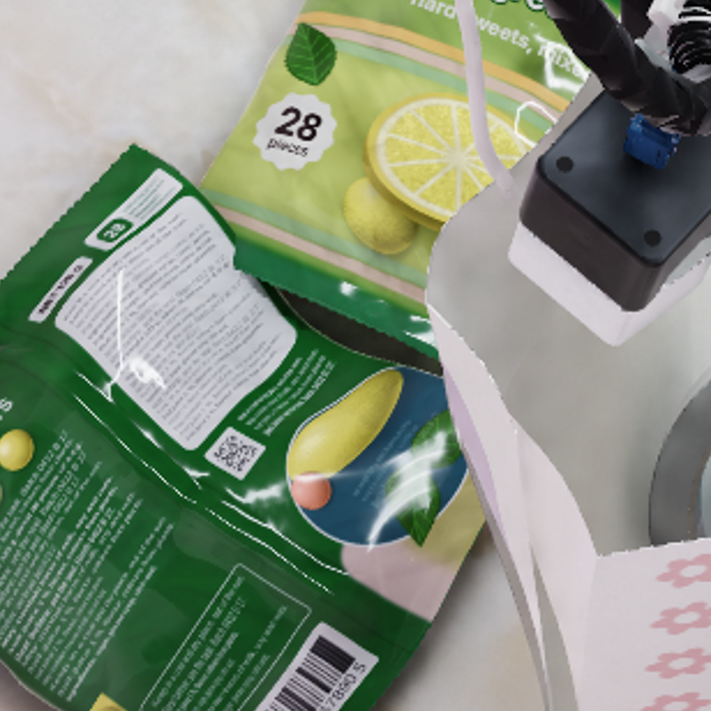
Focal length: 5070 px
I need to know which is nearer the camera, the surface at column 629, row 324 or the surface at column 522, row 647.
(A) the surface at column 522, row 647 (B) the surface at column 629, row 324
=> B
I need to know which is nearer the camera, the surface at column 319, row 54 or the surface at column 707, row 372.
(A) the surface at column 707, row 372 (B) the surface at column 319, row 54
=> A
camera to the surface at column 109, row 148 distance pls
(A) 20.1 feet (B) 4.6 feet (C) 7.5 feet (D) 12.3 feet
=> B
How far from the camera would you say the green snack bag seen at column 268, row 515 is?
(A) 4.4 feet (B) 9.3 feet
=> A
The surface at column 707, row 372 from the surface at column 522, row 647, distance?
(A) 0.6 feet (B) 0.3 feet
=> A
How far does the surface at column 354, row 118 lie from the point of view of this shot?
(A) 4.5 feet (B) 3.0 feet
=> A
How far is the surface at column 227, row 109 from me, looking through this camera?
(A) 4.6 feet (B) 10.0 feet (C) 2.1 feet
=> A
